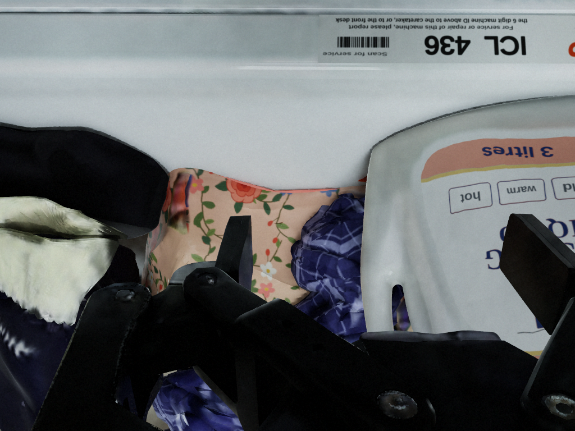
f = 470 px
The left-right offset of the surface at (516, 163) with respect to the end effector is 4.3 inches right.
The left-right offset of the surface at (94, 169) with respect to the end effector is 6.8 inches left.
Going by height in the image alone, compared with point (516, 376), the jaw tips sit higher.
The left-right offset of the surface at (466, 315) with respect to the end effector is 2.9 inches right.
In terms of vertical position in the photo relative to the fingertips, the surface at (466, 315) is further down.
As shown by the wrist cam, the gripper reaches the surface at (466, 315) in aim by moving down.
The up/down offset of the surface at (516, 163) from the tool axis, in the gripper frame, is 0.7 inches down.
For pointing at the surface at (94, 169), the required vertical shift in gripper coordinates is down.
